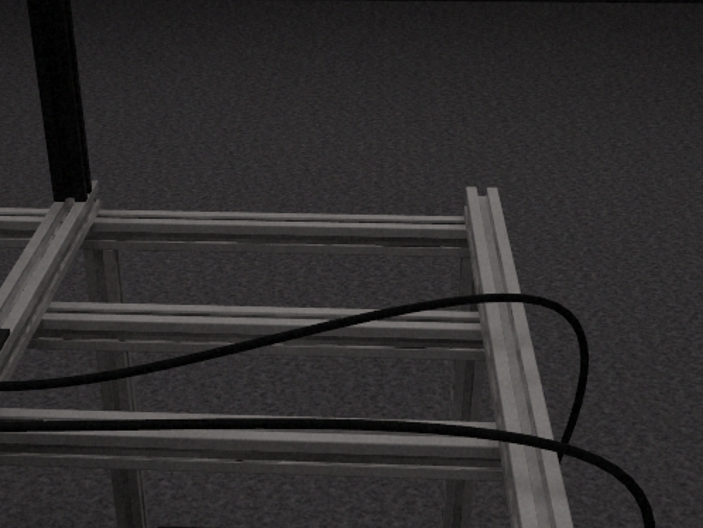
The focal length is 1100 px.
In this image, the depth of point column 254, row 446 is roughly 19.5 inches.
Seen from the camera, point column 93, row 386 lies at a depth of 63.1 inches.
In camera coordinates, point column 386, row 346 has a depth of 23.4 inches.
Measured from the camera, the farther of point column 479, row 405 and point column 620, row 254 is point column 620, row 254.
Taking depth into account, point column 254, row 446 and point column 386, row 346 are 4.8 inches apart.
